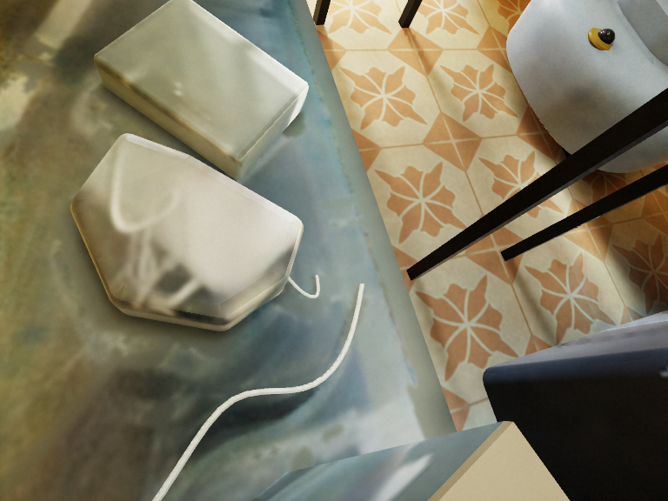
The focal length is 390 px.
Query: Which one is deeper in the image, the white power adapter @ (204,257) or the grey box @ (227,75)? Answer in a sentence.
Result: The grey box, it's more distant.
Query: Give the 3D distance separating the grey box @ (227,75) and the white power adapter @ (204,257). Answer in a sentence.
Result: The distance is about 193 mm.
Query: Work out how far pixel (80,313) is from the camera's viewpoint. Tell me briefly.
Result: Close to 318 mm.
